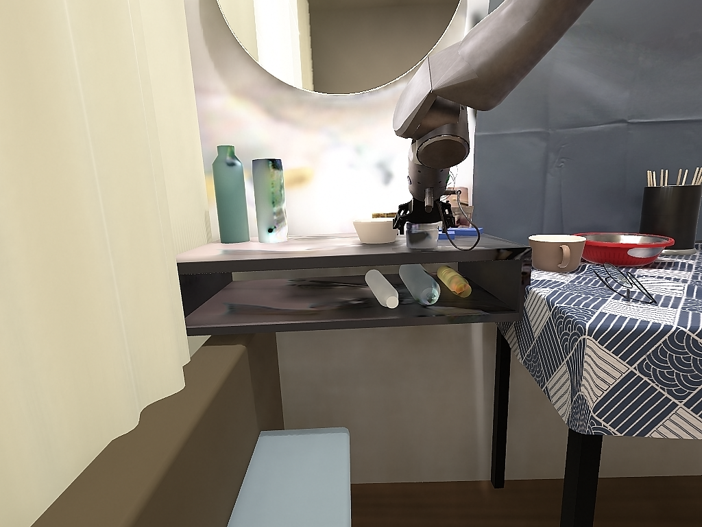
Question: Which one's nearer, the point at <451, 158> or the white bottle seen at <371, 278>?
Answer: point at <451, 158>

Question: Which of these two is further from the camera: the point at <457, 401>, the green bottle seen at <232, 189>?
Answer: point at <457, 401>

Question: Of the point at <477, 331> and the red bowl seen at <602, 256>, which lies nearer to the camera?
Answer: red bowl seen at <602, 256>

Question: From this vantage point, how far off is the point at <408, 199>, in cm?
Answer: 96.1

